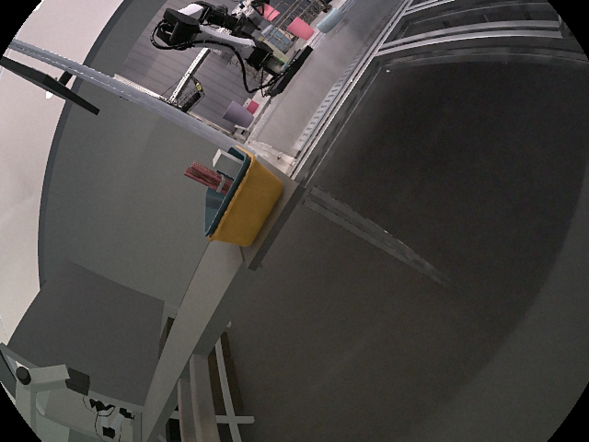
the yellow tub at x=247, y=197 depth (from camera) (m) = 0.27
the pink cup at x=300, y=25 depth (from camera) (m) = 0.71
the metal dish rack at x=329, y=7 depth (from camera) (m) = 0.79
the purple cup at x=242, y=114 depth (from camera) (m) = 0.77
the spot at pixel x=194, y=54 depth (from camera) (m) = 1.11
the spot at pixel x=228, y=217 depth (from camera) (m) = 0.27
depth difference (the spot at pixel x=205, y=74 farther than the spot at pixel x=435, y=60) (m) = 1.01
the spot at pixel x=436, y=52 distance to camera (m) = 0.18
